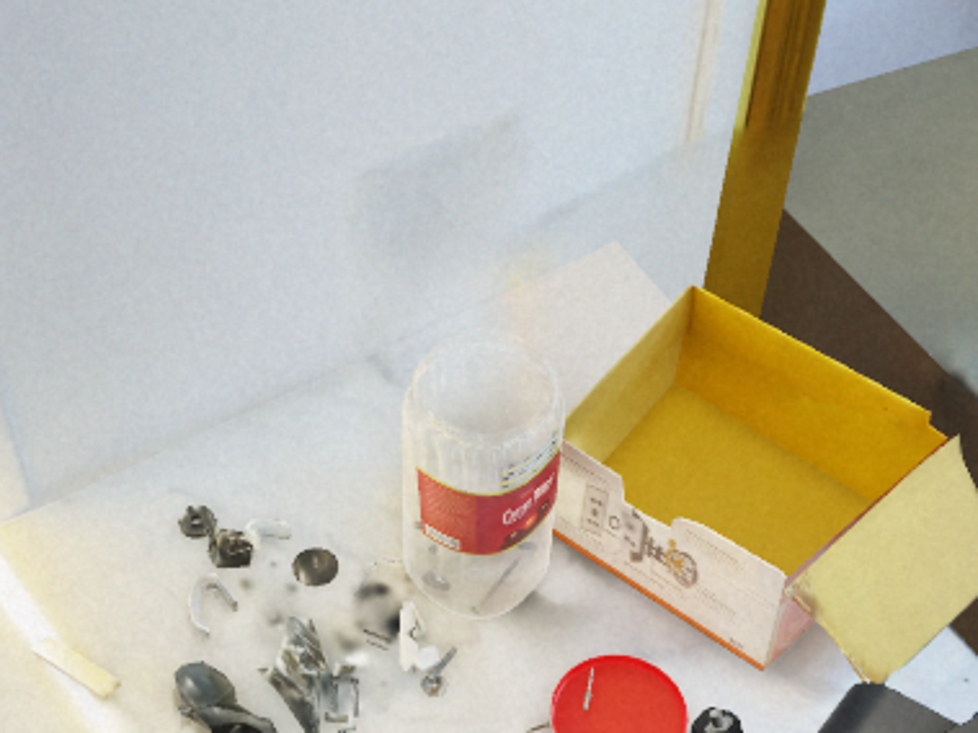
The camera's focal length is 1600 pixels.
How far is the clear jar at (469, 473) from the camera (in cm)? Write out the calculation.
Physical size ≈ 11.7 cm
Opposite edges: (402, 473), (559, 473)
Apparent size = 559 − 402 = 157 px
Distance = focal length × physical size / apparent size = 1600 × 11.7 / 157 = 119.2 cm
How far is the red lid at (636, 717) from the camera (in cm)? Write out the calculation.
Physical size ≈ 10.5 cm
Opposite edges: (552, 717), (688, 717)
Apparent size = 688 − 552 = 136 px
Distance = focal length × physical size / apparent size = 1600 × 10.5 / 136 = 123.5 cm
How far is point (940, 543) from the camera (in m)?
1.22
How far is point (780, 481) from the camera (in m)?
1.37
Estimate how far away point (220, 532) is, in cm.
132.4
